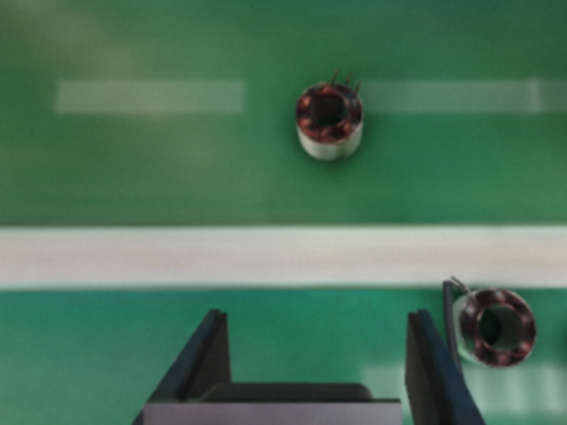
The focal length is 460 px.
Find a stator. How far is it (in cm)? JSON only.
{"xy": [513, 353], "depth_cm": 26.2}
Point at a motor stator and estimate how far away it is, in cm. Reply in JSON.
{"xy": [349, 130], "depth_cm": 29.5}
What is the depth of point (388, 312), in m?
0.298
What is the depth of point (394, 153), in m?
0.327
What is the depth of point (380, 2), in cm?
36.0
